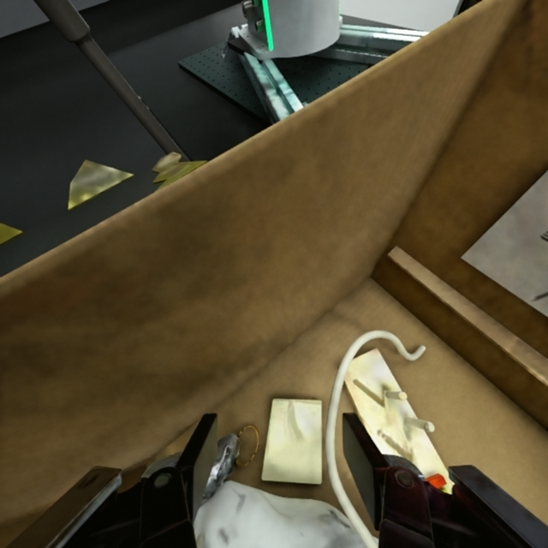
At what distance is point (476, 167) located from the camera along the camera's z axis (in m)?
0.14

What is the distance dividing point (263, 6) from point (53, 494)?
2.087ft

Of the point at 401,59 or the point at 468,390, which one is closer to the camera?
the point at 401,59

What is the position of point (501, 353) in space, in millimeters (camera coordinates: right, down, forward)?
(210, 73, 202)

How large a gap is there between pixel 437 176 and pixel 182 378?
225 mm

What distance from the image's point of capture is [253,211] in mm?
79

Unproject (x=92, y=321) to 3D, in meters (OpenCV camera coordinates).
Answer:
(-0.057, 0.015, 0.068)

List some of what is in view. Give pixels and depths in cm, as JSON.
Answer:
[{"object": "white cable", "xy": [331, 424], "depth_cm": 15.3}, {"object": "cream rectangular block", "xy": [294, 463], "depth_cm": 21.6}]

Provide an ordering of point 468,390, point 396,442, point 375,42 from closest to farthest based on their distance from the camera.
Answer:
point 396,442, point 468,390, point 375,42

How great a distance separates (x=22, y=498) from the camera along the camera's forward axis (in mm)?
122

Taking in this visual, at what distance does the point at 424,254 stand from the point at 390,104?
0.543 feet

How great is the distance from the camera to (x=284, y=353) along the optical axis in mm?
278

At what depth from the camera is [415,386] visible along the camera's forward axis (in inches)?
9.58

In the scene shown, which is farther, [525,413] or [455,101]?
[525,413]

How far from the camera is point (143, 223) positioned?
0.06m

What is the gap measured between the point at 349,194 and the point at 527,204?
0.10m

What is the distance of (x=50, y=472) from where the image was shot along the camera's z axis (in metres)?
0.12

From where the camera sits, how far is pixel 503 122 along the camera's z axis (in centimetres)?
11.6
